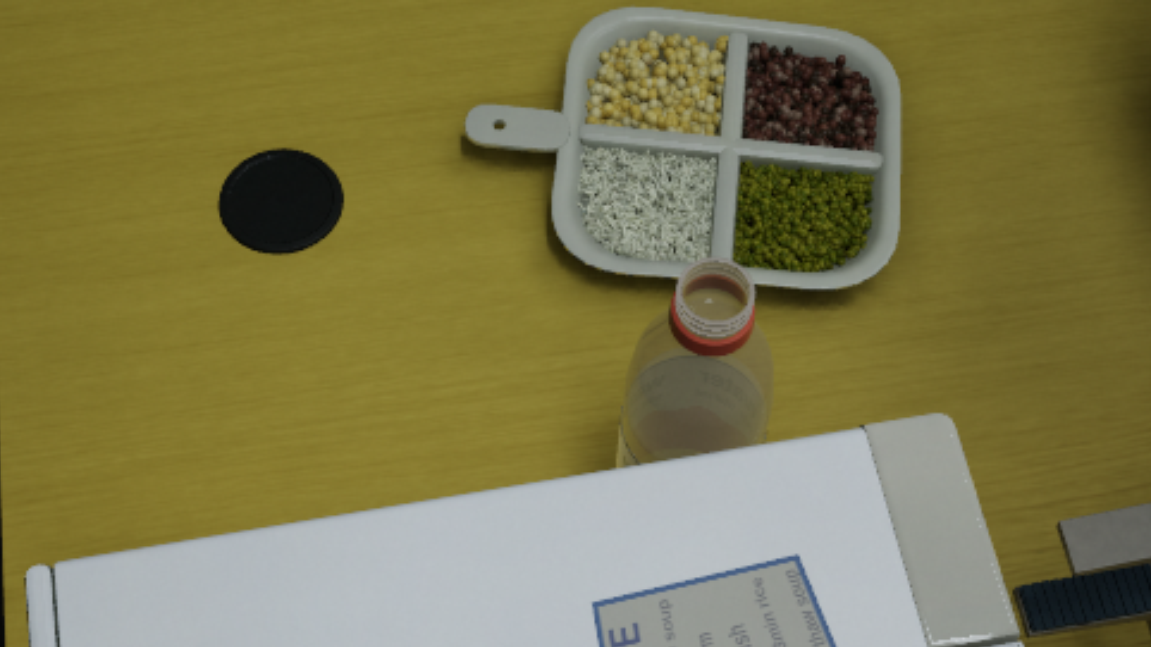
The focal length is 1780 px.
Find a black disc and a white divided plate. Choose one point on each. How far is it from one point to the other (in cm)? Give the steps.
Black disc: pixel (285, 182), depth: about 88.4 cm
White divided plate: pixel (884, 161), depth: about 88.1 cm
Difference in the image plane: about 29.7 cm
Depth difference = 88.4 - 88.1 = 0.3 cm
Total distance = sqrt(difference in the image plane^2 + depth difference^2) = sqrt(29.7^2 + 0.3^2) = 29.7 cm
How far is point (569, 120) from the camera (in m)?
0.88
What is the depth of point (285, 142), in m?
0.90
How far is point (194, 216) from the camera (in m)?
0.88
